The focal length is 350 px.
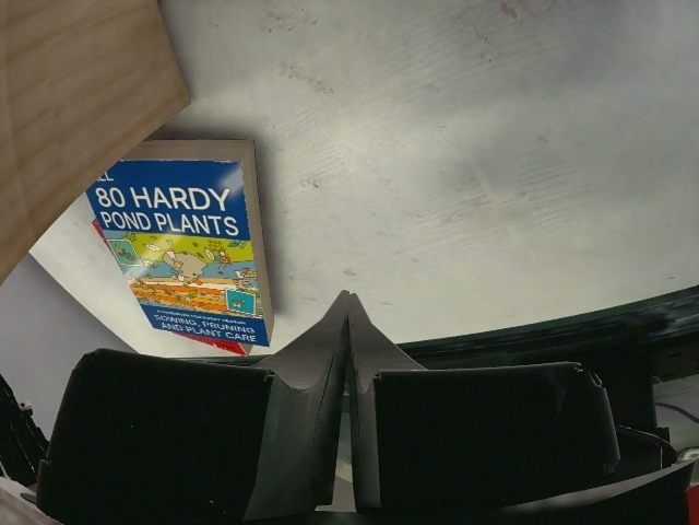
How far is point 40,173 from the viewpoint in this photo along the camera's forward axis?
0.347 ft

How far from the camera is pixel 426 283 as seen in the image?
25.5 centimetres

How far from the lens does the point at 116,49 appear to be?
0.128 m

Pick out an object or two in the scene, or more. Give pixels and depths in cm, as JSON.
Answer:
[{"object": "blue book", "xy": [177, 247], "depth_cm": 23.5}]

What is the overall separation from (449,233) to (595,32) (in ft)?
0.481

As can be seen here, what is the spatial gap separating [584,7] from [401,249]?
7.29 inches

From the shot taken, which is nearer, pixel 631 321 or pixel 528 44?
pixel 528 44

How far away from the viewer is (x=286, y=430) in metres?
0.029

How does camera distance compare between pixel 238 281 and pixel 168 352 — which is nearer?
pixel 238 281

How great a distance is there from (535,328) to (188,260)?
0.302 meters

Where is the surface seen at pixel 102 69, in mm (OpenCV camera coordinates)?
(-122, -95, 124)

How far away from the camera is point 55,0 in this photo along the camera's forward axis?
0.278 feet

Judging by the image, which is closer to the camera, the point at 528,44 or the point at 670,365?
the point at 528,44

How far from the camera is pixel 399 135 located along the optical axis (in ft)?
0.581

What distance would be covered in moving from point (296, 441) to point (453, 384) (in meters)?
0.020

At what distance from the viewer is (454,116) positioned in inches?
6.30

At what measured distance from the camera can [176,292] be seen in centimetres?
27.4

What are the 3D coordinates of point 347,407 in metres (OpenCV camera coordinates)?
(-0.002, 0.214, 0.488)
